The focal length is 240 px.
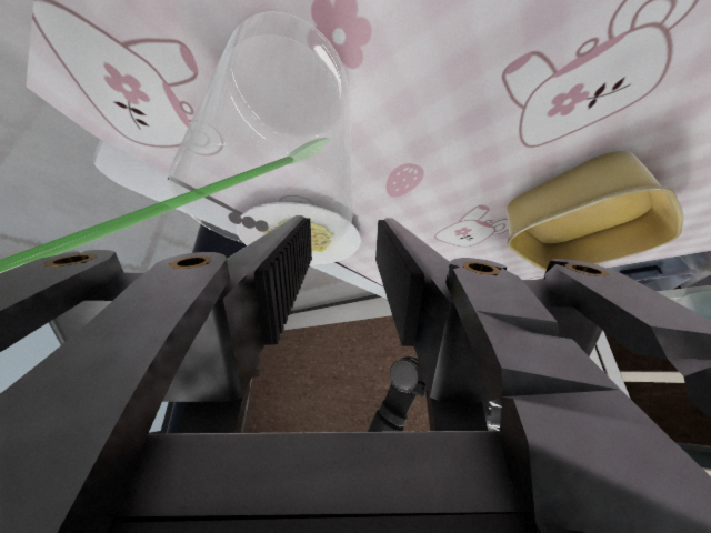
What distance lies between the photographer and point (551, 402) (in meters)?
0.018

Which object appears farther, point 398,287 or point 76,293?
point 398,287

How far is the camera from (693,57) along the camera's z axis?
0.454ft

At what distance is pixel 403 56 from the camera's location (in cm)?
13.8

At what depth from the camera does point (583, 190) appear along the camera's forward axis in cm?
20.1

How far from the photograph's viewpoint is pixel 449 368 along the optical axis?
43 millimetres

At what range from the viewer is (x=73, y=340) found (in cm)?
2.2

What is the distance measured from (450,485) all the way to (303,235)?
0.085m

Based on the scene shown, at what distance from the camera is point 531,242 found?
1.003ft

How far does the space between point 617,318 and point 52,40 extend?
0.276 metres

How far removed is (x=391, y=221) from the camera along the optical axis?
10.1 cm

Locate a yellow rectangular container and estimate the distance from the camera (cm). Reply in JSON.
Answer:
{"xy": [563, 208], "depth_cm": 20.9}

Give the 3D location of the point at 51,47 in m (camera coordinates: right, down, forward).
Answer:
(-0.182, -0.132, 0.142)

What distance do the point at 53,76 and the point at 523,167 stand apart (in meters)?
0.357

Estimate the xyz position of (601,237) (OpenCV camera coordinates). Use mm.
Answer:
(313, -37, 301)

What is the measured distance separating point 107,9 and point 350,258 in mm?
322

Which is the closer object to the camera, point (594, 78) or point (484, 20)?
point (484, 20)

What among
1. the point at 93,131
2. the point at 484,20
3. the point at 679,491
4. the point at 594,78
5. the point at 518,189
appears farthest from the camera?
the point at 518,189
